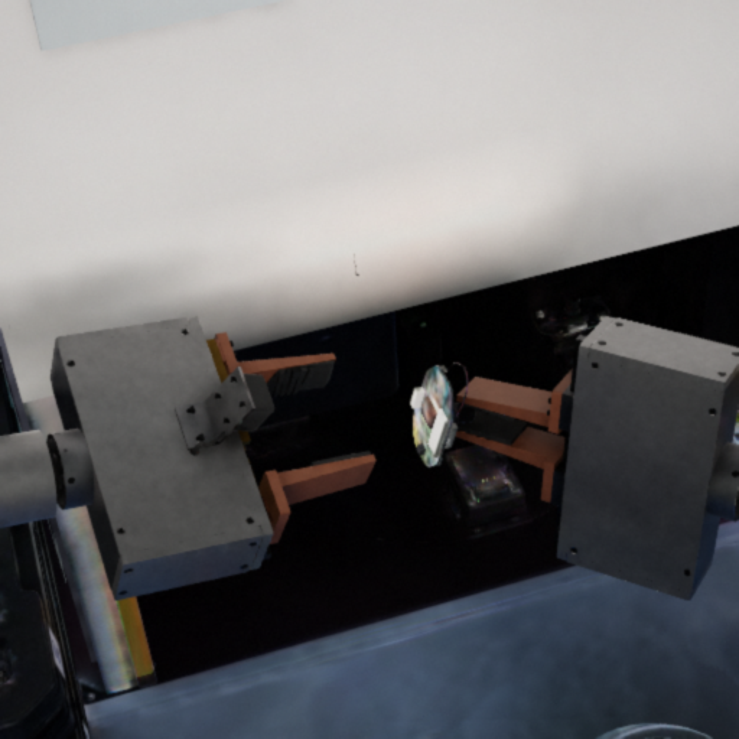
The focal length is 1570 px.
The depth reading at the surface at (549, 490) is 91.6 centimeters.
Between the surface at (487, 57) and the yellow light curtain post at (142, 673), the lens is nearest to the surface at (487, 57).
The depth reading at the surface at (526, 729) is 126.9 centimeters.
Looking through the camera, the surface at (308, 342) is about 121.7 centimeters away.
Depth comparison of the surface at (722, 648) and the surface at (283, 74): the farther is the surface at (722, 648).
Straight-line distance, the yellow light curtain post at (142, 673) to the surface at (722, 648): 47.6 centimeters.
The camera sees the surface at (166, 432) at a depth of 85.1 centimeters.
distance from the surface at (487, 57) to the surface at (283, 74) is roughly 12.4 centimeters
